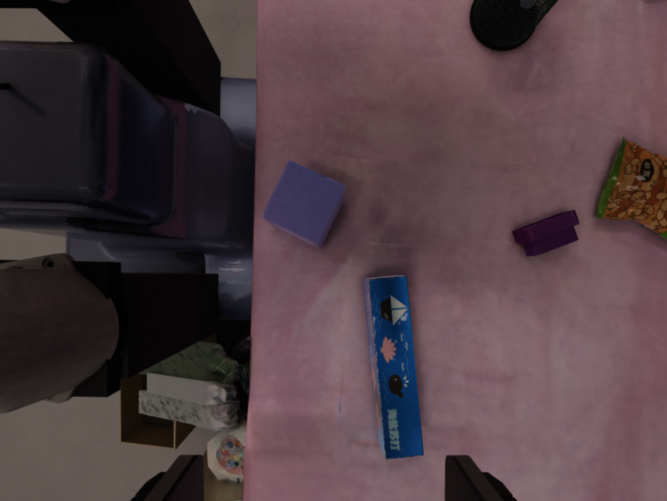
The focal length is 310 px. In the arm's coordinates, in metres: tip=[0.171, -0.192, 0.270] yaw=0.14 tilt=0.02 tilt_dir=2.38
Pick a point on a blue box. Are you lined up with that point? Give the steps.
Blue box: pixel (393, 318)
Where the gripper would land: (328, 328)
Gap right in the picture ~ 0.075 m
Gap up in the picture ~ 0.022 m
Picture right, in the arm's axes = (cos(yaw), sin(yaw)) = (cos(0.14), sin(0.14)) = (0.990, 0.140)
Picture up, in the arm's axes = (-sin(yaw), cos(yaw)) = (-0.140, 0.990)
Move = gap right * picture right + gap up * picture up = 0.075 * (0.990, 0.140) + 0.022 * (-0.140, 0.990) = (0.071, 0.032) m
New position = tip + move = (0.171, -0.192) + (0.071, 0.032) = (0.242, -0.160) m
Distance to move = sqrt(0.071**2 + 0.032**2) = 0.078 m
Lined up (within 0.02 m)? 0.078 >= 0.02, so no
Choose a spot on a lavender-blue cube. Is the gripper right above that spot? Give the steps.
Lavender-blue cube: pixel (311, 207)
Where the gripper would land: (328, 328)
Gap right in the picture ~ -0.017 m
Gap up in the picture ~ 0.144 m
Picture right, in the arm's axes = (cos(yaw), sin(yaw)) = (cos(0.14), sin(0.14)) = (0.990, 0.140)
Picture up, in the arm's axes = (-sin(yaw), cos(yaw)) = (-0.140, 0.990)
Move = gap right * picture right + gap up * picture up = -0.017 * (0.990, 0.140) + 0.144 * (-0.140, 0.990) = (-0.037, 0.140) m
New position = tip + move = (0.171, -0.192) + (-0.037, 0.140) = (0.134, -0.052) m
Distance to move = sqrt((-0.037)**2 + 0.140**2) = 0.145 m
Lined up (within 0.02 m)? 0.145 >= 0.02, so no
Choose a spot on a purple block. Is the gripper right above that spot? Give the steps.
Purple block: pixel (551, 226)
Where the gripper would land: (328, 328)
Gap right in the picture ~ 0.270 m
Gap up in the picture ~ 0.129 m
Picture right, in the arm's axes = (cos(yaw), sin(yaw)) = (cos(0.14), sin(0.14)) = (0.990, 0.140)
Picture up, in the arm's axes = (-sin(yaw), cos(yaw)) = (-0.140, 0.990)
Move = gap right * picture right + gap up * picture up = 0.270 * (0.990, 0.140) + 0.129 * (-0.140, 0.990) = (0.249, 0.166) m
New position = tip + move = (0.171, -0.192) + (0.249, 0.166) = (0.420, -0.026) m
Distance to move = sqrt(0.249**2 + 0.166**2) = 0.299 m
Lined up (within 0.02 m)? 0.299 >= 0.02, so no
